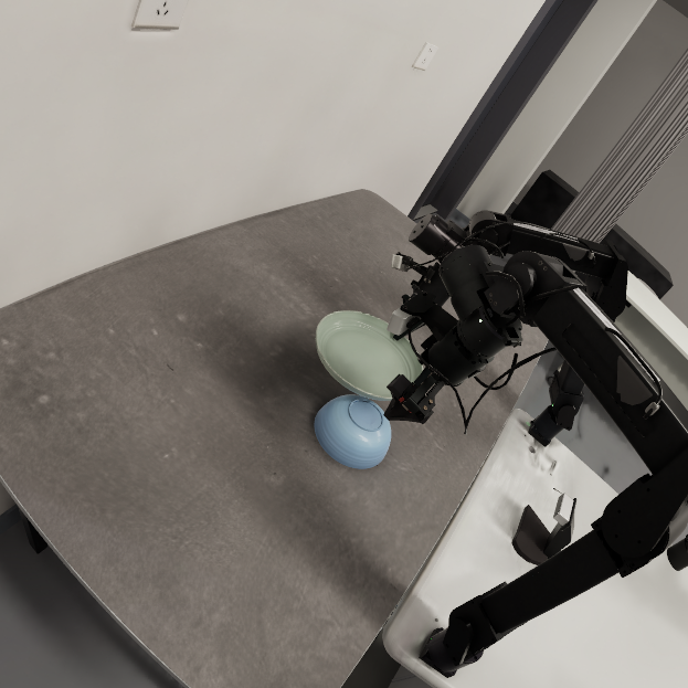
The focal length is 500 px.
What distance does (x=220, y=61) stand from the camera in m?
0.728

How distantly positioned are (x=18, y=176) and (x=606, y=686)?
1.229 metres

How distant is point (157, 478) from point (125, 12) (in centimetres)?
63.1

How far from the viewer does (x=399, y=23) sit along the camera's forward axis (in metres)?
1.026

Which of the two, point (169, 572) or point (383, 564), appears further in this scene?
point (383, 564)

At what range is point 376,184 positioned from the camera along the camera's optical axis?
5.480 feet

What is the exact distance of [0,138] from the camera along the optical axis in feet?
1.638

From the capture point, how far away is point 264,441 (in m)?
0.735

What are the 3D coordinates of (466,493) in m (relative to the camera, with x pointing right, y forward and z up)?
(0.221, 0.845, -0.266)

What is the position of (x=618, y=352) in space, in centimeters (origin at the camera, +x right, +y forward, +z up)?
(23.4, 37.9, -0.3)

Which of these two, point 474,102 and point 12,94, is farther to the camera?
point 474,102

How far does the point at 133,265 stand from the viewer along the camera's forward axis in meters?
0.880

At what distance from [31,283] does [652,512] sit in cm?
89.5

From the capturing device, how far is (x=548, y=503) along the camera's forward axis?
90.3cm

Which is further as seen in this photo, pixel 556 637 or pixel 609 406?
pixel 556 637

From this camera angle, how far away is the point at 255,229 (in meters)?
1.142

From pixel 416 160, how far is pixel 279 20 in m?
1.130
